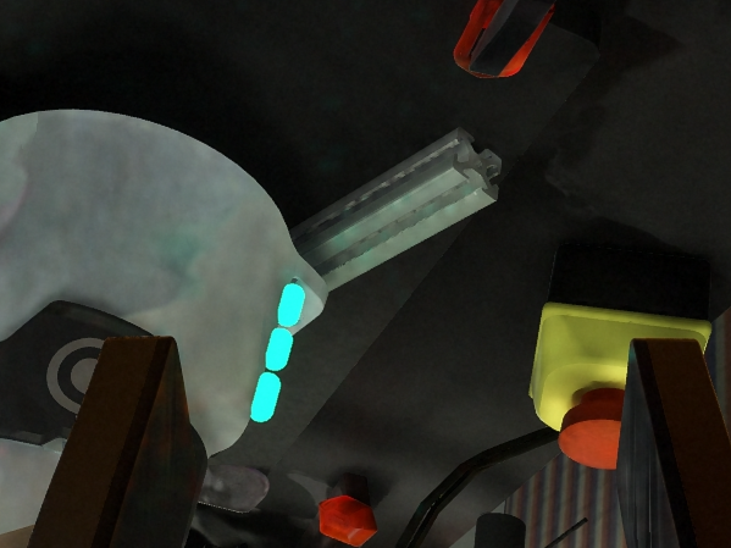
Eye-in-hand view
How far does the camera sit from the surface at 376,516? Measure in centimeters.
90.2 centimeters
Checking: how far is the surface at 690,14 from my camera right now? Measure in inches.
20.0 inches
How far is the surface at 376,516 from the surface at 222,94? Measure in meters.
0.420 meters
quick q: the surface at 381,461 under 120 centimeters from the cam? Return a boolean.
true
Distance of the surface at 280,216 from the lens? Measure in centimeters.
55.5 centimeters
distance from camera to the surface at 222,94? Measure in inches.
22.4 inches
